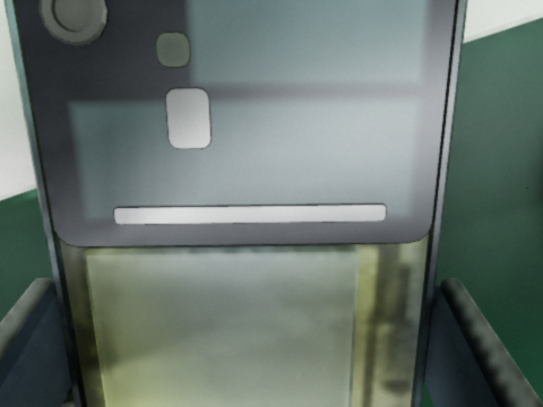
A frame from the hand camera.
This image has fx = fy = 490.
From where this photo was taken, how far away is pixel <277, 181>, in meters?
Roughly 0.091 m from the viewpoint.

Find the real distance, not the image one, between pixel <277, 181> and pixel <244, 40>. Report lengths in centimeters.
It's about 2.6 cm.

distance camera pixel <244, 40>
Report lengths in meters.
It's roughly 0.082 m from the lens.

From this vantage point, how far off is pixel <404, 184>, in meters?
0.091 m from the camera.

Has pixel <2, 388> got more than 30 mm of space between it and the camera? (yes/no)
yes

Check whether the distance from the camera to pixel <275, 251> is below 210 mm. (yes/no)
yes

